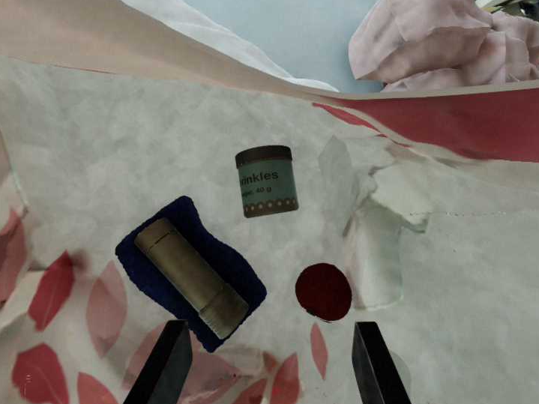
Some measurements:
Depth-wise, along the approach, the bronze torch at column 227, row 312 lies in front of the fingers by 5.2 cm.
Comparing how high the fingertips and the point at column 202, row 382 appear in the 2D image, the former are higher.
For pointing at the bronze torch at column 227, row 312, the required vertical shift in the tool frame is down.
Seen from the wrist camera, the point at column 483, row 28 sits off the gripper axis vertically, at 14.7 cm up.
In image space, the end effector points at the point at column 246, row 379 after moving down.
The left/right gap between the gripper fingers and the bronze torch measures 3.4 cm to the left.
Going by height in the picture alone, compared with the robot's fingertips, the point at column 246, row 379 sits lower.
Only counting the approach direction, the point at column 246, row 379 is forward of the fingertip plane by 6.2 cm.
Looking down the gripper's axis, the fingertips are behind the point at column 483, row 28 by 15.2 cm.
